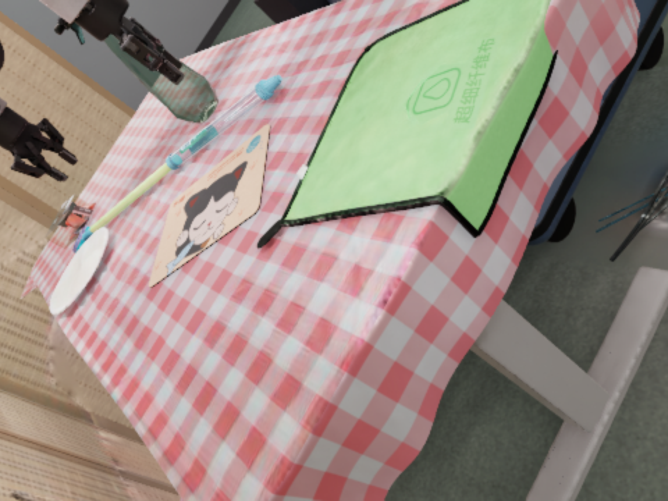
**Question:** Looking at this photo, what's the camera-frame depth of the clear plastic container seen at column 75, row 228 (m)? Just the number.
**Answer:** 1.39

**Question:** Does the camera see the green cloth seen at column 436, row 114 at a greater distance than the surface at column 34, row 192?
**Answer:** no

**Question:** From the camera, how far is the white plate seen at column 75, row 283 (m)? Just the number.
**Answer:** 1.20

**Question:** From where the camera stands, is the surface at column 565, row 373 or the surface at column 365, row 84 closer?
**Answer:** surface at column 365, row 84

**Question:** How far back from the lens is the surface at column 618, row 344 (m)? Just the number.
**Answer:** 1.10

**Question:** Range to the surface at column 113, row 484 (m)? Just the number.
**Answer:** 1.31

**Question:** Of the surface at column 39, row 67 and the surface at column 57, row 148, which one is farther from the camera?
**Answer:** surface at column 39, row 67

